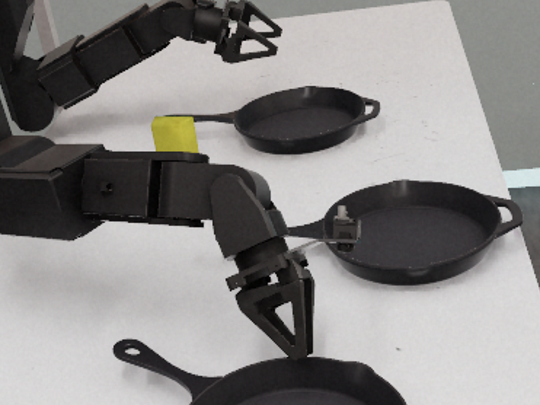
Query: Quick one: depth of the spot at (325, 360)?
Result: about 0.86m
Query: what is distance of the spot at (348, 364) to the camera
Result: about 0.85m
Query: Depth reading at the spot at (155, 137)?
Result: about 1.36m
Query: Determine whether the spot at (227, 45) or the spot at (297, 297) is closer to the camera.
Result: the spot at (297, 297)
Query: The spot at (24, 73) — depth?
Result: about 1.52m
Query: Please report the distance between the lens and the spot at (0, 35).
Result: about 1.47m
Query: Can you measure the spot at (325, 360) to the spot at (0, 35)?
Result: about 0.92m
